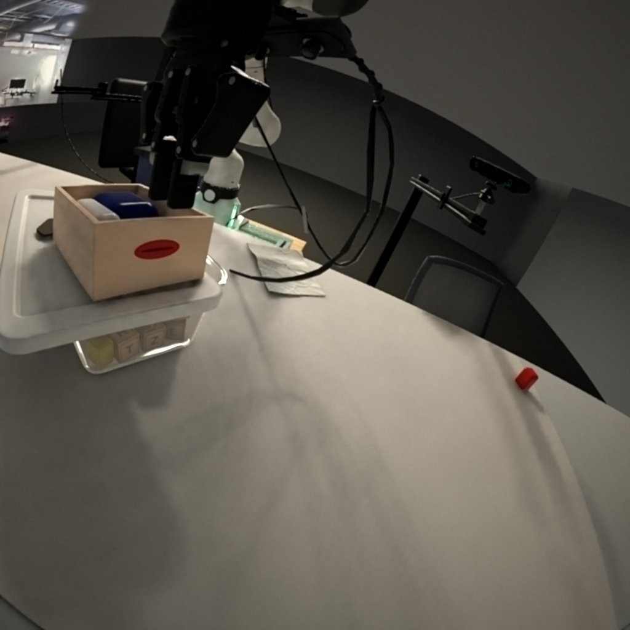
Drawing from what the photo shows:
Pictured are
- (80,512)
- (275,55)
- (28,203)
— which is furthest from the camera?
(28,203)

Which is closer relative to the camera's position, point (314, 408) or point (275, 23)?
point (275, 23)

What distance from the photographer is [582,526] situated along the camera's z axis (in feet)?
1.004

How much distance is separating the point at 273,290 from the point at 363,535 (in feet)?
1.355

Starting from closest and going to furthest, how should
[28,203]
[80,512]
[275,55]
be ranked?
[80,512] → [275,55] → [28,203]

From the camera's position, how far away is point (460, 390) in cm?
52.0

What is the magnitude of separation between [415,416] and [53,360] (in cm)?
48.0

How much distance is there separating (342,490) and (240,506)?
0.108 m

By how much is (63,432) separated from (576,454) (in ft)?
2.913

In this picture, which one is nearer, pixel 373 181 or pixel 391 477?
pixel 373 181

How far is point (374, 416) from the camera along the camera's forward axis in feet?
1.295

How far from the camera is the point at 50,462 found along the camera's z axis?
18.3 cm

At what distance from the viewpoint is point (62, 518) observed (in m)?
0.153

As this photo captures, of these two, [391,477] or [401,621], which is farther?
[391,477]

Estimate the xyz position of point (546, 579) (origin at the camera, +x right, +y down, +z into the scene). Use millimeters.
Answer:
(307, 352, 222)

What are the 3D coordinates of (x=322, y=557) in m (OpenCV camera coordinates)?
(0.006, 0.216, 0.220)

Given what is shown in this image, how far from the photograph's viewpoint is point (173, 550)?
7.08 inches

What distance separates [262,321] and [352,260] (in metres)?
0.179

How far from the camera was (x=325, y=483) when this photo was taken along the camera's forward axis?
0.288 m

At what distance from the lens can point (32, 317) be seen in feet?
0.534

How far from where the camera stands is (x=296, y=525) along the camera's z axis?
240 millimetres

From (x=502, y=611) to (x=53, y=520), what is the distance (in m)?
0.452

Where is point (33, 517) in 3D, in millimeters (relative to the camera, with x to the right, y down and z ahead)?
(-227, 163, 138)
